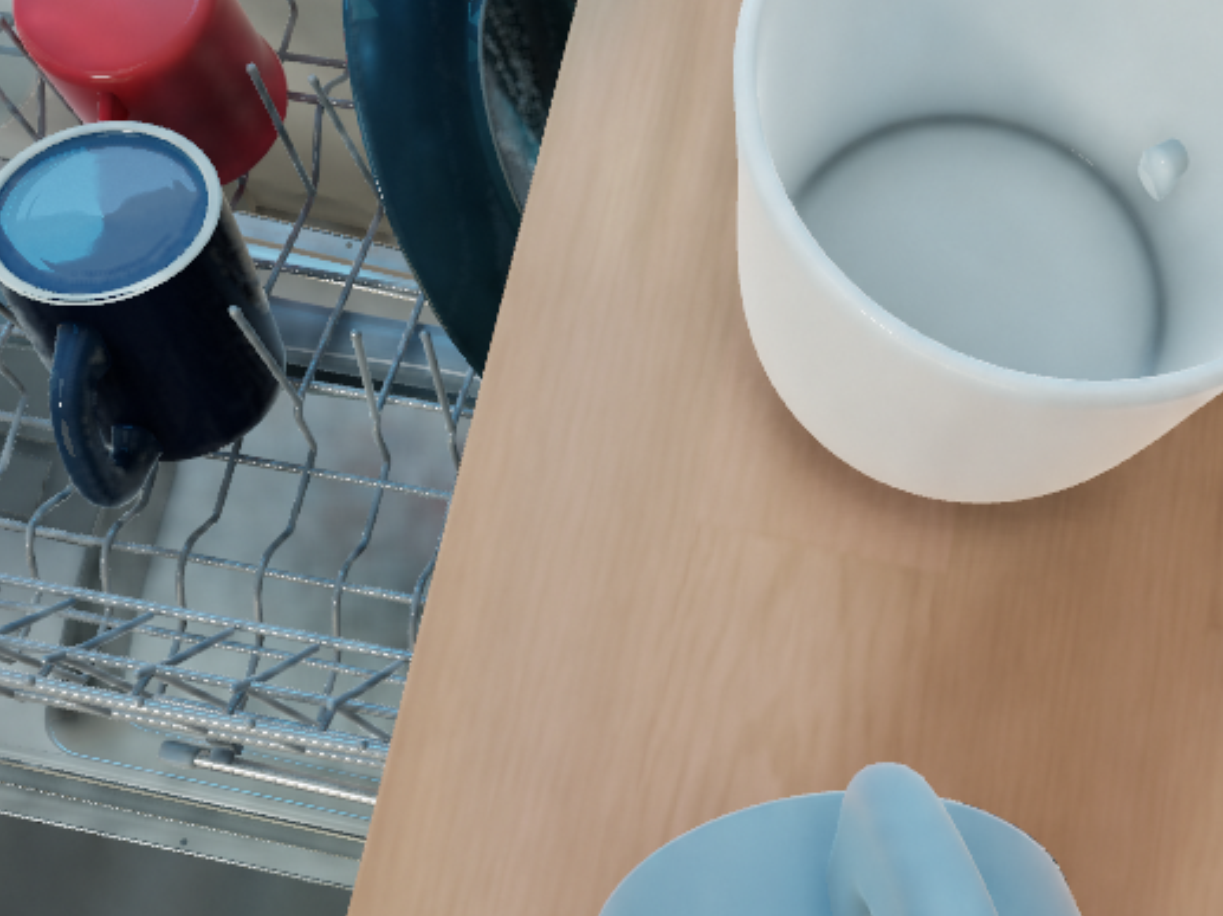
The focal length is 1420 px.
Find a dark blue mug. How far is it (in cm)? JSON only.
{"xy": [133, 368], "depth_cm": 50.0}
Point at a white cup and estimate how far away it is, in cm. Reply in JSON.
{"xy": [1136, 67], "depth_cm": 27.0}
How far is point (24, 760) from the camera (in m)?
0.890
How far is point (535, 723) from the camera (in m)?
0.273
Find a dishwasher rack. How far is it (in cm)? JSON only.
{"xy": [410, 365], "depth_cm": 59.0}
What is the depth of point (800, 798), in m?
0.195
